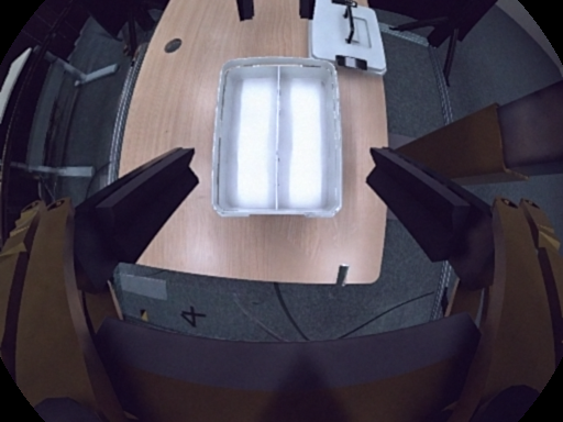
[request] How far does the camera sit from the point at (253, 310) (m)?
[reply] 1.049
[request] How far does the camera sit from the point at (372, 277) (m)?
[reply] 0.414
[request] How far does the camera sit from the white storage box seen at (216, 151) (m)?
[reply] 0.272
[request] How far does the camera sit from the point at (223, 182) (m)?
[reply] 0.302
[request] How far does the camera sit from the point at (62, 177) (m)?
[reply] 1.043
[request] How far does the camera sit from the point at (451, 335) (m)?
[reply] 0.016
[request] Tell me the distance from the viewpoint to the point at (203, 250). (in m)
[reply] 0.413
[request] In three-dimensional space, how far apart are the white storage box seen at (216, 151) and the point at (372, 277) (m)?
[reply] 0.378
